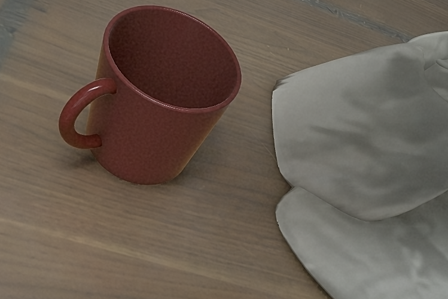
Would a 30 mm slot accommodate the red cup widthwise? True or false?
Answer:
false
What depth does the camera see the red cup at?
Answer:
327 mm
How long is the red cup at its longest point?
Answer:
111 mm
